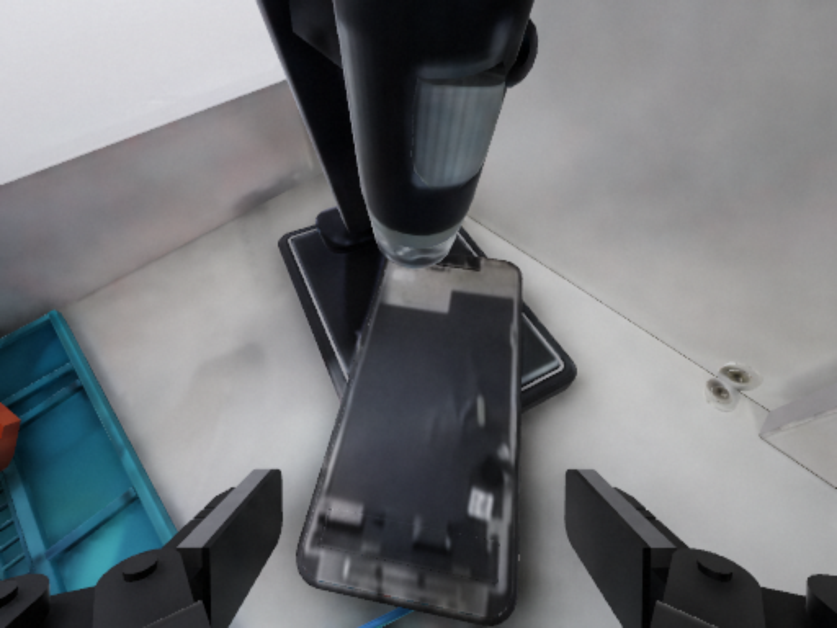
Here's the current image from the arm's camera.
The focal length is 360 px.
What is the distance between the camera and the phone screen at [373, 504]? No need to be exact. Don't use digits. Five inches
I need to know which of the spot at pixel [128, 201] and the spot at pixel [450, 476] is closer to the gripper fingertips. The spot at pixel [450, 476]
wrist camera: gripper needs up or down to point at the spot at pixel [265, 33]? Up
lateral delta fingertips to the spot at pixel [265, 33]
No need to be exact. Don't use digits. Left by four inches
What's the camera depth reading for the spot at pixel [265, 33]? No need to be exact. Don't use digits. Nine inches
